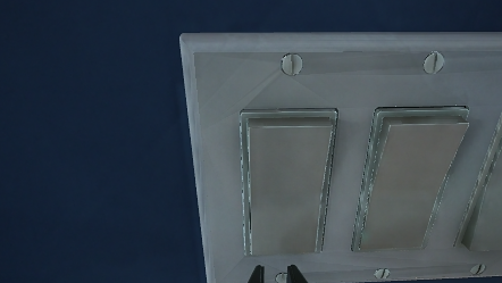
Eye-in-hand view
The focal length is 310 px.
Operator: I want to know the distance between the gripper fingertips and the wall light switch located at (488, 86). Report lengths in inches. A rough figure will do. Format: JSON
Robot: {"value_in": 4}
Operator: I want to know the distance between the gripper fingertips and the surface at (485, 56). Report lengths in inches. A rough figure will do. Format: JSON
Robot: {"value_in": 4}
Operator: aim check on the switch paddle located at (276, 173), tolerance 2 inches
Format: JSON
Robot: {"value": true}
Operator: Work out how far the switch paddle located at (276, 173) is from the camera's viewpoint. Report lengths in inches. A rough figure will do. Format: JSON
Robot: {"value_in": 4}
